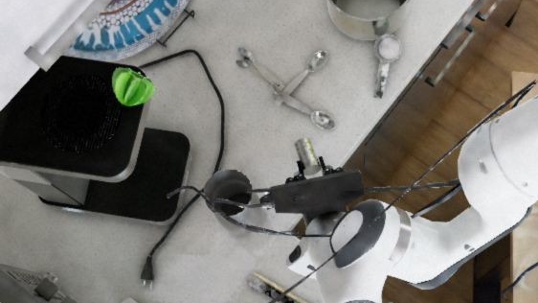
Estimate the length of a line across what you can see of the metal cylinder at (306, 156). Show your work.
Real size ≈ 6.8 cm
Edge pixels: (300, 138), (313, 174)
Size in pixels = sqrt((313 - 300)^2 + (174 - 138)^2) = 38 px
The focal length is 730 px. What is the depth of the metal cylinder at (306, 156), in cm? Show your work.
Depth = focal length * real size / size in pixels = 730 * 6.8 / 38 = 130.6 cm
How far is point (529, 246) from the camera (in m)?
1.476
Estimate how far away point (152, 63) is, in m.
1.436
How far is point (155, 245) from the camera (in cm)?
133.0
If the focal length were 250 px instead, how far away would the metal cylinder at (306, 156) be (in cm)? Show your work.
Depth = focal length * real size / size in pixels = 250 * 6.8 / 38 = 44.7 cm
